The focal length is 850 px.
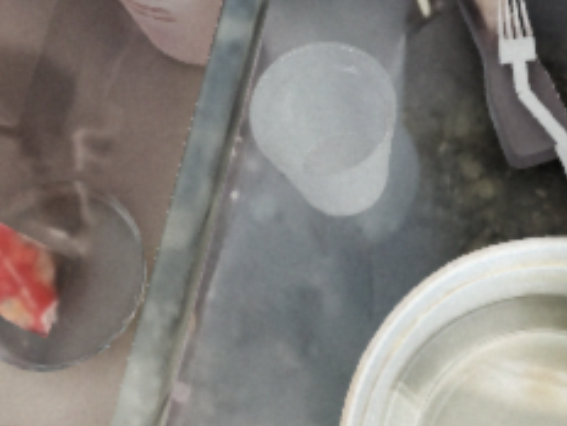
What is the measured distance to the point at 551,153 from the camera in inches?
18.12

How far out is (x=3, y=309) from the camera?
4.236 feet

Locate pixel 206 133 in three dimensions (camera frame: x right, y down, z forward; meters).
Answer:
(-0.045, -0.046, 0.494)

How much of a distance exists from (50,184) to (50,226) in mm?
71

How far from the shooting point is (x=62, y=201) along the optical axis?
1.396 m

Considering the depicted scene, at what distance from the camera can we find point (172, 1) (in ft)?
3.968

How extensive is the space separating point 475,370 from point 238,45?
0.757ft

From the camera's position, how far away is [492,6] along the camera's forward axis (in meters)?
0.483

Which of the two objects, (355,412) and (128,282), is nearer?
(355,412)

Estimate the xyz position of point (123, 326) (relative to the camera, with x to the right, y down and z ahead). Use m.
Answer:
(-0.238, 0.169, 1.279)

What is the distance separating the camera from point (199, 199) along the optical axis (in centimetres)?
48.4

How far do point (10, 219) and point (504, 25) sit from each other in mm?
1082

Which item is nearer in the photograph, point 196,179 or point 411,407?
point 411,407

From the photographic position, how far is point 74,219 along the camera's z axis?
138.5cm

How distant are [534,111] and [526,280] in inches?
4.57

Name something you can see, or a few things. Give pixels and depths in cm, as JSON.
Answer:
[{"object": "dark flat utensil", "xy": [521, 153], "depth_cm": 45.7}, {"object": "clear plastic tumbler", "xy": [338, 101], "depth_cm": 46.3}]

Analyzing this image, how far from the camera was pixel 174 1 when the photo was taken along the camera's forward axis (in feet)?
3.968

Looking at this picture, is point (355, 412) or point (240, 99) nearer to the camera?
point (355, 412)
